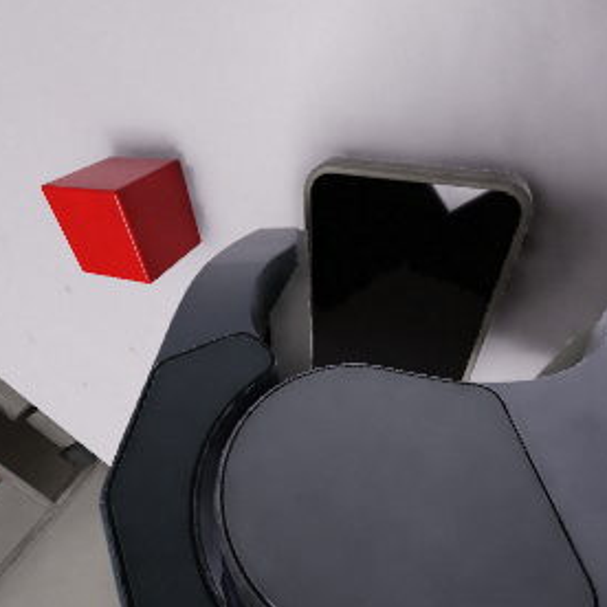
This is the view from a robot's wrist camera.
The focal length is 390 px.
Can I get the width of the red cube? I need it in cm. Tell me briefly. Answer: Maybe 5.4 centimeters.
